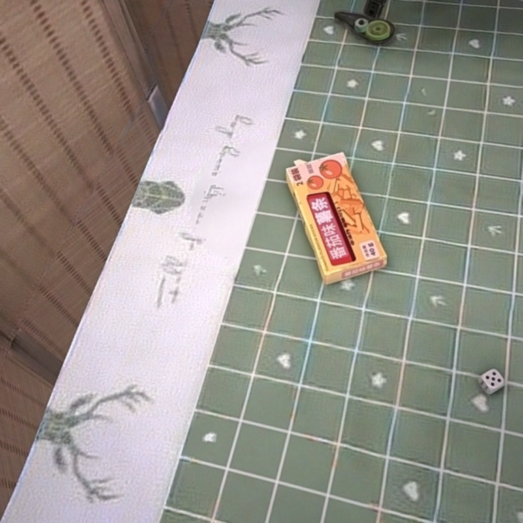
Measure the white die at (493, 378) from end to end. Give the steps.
True size ≈ 2.2 cm
Endpoints: (482, 387), (501, 374)
Size in the image = √((501 - 482)² + (387 - 374)²) = 23 px
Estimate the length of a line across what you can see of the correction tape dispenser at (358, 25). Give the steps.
True size ≈ 8.9 cm
Endpoints: (334, 20), (394, 34)
Size in the image = √((394 - 334)² + (34 - 20)²) = 62 px
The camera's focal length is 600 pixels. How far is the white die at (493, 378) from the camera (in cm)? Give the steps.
Distance = focal length × true size / size in the image = 600 × 2.2 / 23 = 57.4 cm
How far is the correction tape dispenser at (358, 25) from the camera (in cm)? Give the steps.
Distance = focal length × true size / size in the image = 600 × 8.9 / 62 = 86.1 cm
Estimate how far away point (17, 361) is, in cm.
116.8
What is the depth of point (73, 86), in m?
0.91
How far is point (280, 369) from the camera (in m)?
0.62
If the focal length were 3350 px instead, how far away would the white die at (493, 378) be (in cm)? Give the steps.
Distance = focal length × true size / size in the image = 3350 × 2.2 / 23 = 320.4 cm
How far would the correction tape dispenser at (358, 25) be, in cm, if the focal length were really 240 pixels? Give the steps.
Distance = focal length × true size / size in the image = 240 × 8.9 / 62 = 34.5 cm
